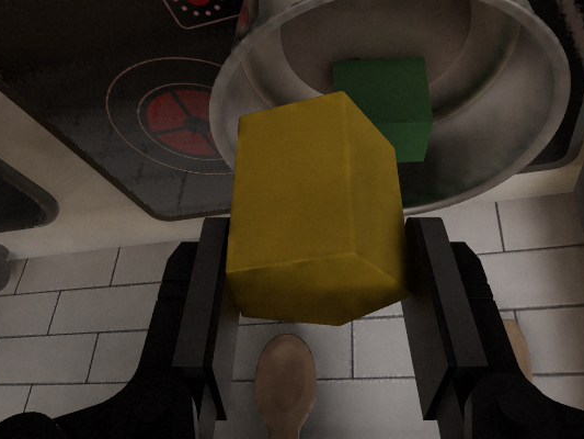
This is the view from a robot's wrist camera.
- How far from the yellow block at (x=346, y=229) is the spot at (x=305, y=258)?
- Straight line: 0.9cm.
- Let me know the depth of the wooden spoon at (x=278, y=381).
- It's roughly 26.6cm from the lens.
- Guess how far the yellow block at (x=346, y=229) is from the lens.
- 8.4cm or so.
